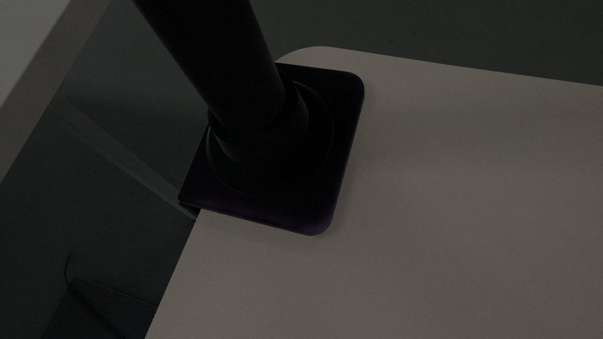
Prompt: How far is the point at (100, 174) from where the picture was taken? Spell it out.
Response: One thousand one hundred thirty-five millimetres

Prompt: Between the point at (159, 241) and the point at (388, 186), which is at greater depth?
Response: The point at (159, 241)

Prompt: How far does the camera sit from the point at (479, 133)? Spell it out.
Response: One hundred seventy millimetres

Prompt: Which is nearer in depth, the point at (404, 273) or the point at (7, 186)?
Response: The point at (404, 273)

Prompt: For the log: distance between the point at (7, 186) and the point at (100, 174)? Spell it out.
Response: Two hundred ninety-one millimetres

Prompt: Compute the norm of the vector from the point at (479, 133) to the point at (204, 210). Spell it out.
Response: One hundred nineteen millimetres

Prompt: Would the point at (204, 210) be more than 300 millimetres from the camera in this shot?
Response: No

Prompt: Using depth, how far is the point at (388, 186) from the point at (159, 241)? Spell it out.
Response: Nine hundred forty-five millimetres

